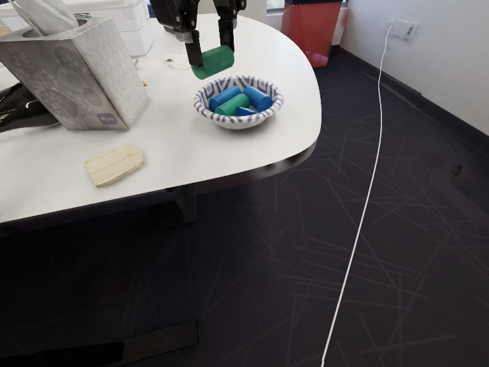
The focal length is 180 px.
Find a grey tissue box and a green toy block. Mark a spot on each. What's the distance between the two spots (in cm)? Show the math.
Grey tissue box: pixel (84, 65), depth ≈ 23.9 cm
Green toy block: pixel (211, 58), depth ≈ 24.3 cm
Difference in the image plane ≈ 16.6 cm
Depth difference = 24.3 − 23.9 = 0.4 cm
Total distance = √(difference in the image plane² + depth difference²) = √(16.6² + 0.4²) = 16.6 cm
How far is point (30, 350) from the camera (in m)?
0.715
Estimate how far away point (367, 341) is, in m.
0.694
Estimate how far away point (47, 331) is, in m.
0.751
